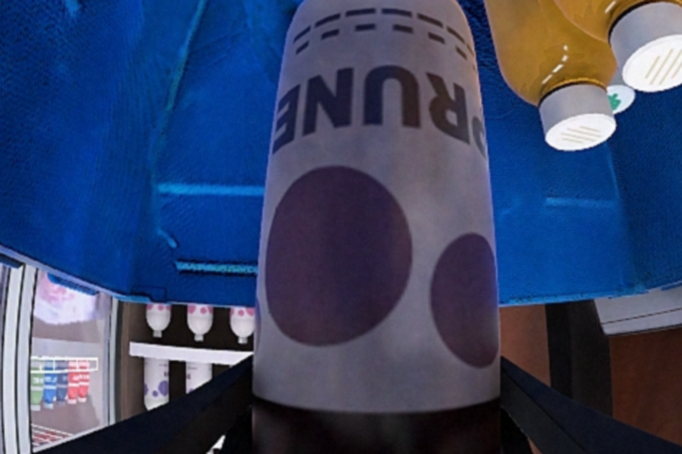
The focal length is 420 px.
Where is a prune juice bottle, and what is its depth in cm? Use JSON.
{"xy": [329, 355], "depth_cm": 7.9}
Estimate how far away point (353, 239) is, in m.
0.086
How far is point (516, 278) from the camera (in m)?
0.274
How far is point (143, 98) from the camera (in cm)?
21.5
